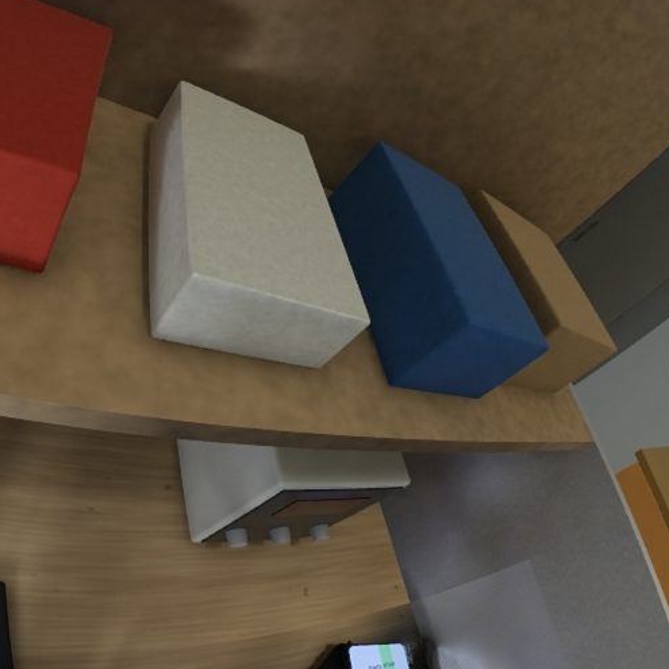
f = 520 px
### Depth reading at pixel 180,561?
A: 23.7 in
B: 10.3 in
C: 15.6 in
C: 15.6 in

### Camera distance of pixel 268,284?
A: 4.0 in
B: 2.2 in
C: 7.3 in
C: 7.3 in

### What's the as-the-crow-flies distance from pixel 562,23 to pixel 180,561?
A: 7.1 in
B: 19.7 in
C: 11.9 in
B: 19.7 in

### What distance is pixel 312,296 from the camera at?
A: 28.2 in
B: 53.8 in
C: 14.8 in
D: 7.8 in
D: 7.8 in

